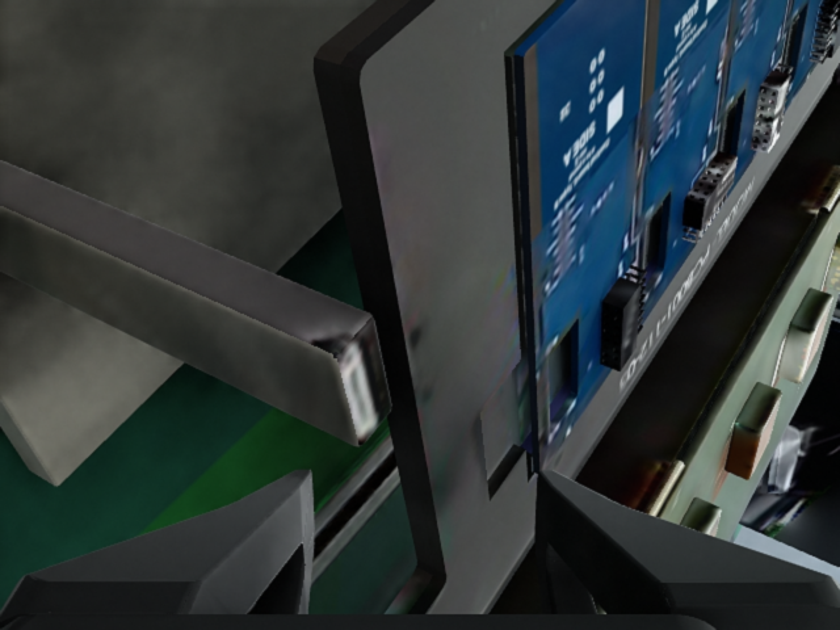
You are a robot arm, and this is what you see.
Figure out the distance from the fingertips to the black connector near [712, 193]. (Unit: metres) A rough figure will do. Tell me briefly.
That's about 0.11 m.
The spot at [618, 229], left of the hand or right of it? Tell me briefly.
Right, no doubt.
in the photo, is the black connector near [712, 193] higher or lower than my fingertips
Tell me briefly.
The black connector near [712, 193] is higher in the photo.
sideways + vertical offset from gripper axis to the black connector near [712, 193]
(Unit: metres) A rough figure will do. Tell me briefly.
You'd move 0.07 m right and 0.03 m up.
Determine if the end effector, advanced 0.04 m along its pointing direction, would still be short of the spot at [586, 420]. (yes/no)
Yes
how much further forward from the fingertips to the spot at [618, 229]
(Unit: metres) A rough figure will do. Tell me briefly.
Approx. 0.05 m.
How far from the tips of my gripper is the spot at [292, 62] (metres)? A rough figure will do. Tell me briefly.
Distance is 0.14 m.
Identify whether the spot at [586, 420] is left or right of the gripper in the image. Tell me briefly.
Pretty sure it's right.
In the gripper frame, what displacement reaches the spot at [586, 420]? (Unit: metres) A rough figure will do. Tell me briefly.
Move 0.04 m right, 0.02 m down and 0.07 m forward.
